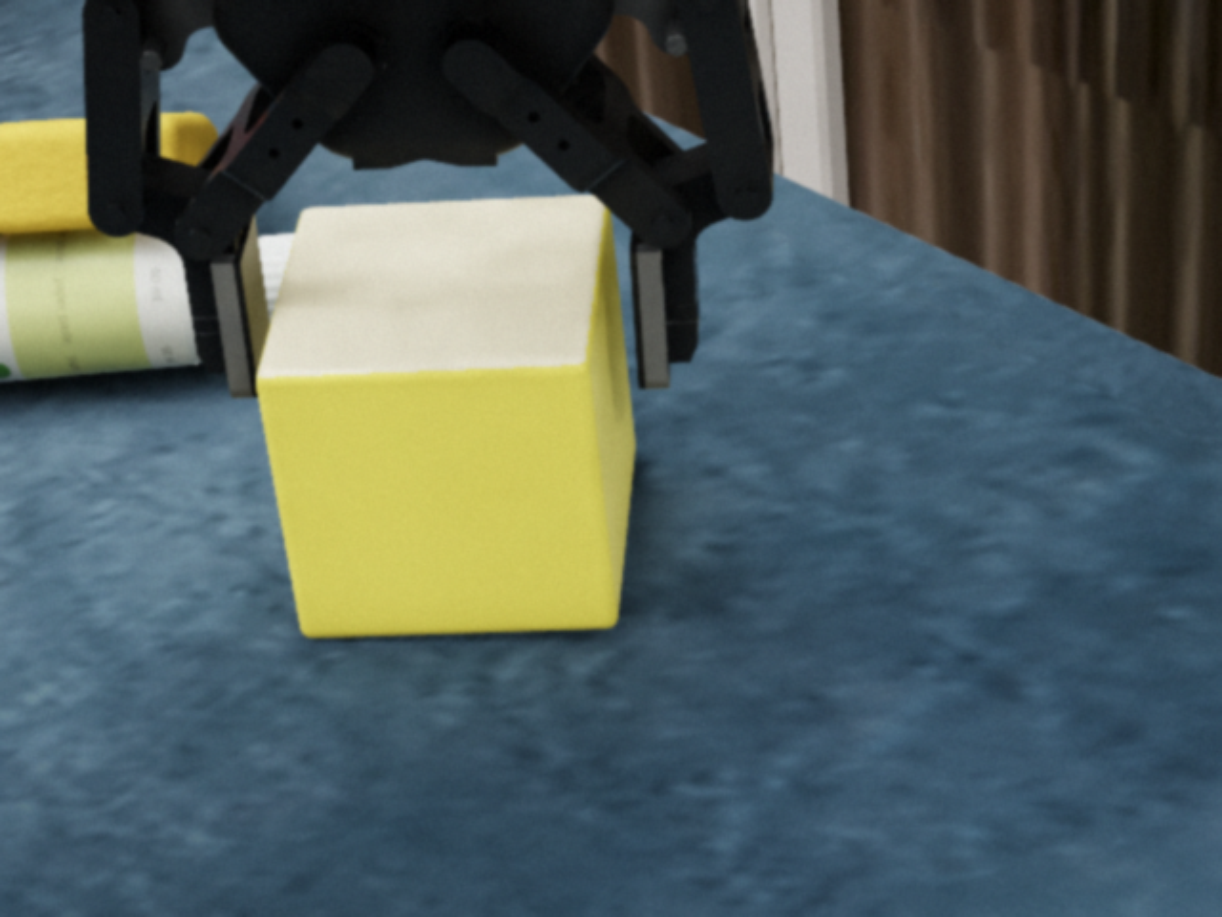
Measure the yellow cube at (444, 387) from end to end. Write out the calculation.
Actual span ≈ 9.9 cm
Edge pixels: (436, 202), (455, 634)
Span in the image = √((455 − 436)² + (634 − 202)²) = 432 px
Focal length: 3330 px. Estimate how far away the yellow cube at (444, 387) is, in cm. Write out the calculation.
Depth = focal length × actual span ÷ span in the image = 3330 × 9.9 ÷ 432 = 76.3 cm
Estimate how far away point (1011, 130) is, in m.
1.273
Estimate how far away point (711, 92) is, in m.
0.698
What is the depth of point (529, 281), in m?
0.738
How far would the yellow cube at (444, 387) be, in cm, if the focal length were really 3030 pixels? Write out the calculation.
Depth = focal length × actual span ÷ span in the image = 3030 × 9.9 ÷ 432 = 69.4 cm
